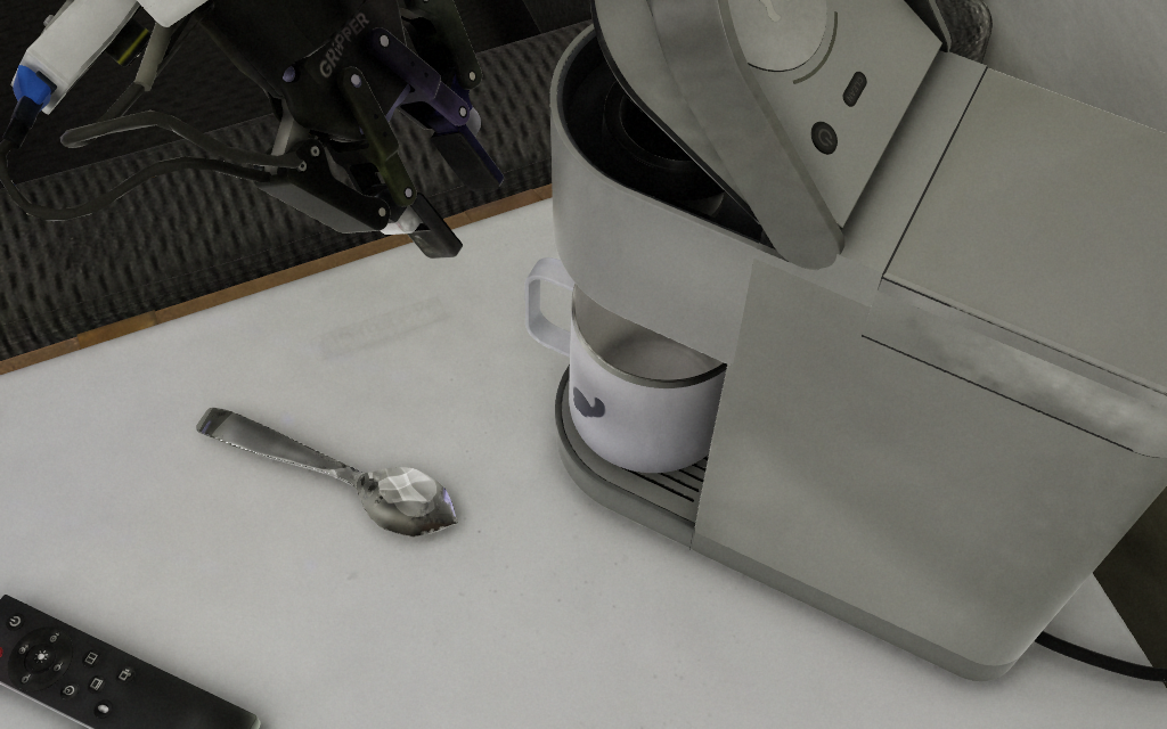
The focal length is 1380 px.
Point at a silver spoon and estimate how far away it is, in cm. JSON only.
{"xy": [390, 494], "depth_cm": 74.5}
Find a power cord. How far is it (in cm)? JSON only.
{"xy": [1135, 669], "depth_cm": 68.0}
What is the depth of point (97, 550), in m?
0.73
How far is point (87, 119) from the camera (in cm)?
118.7
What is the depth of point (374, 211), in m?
0.61
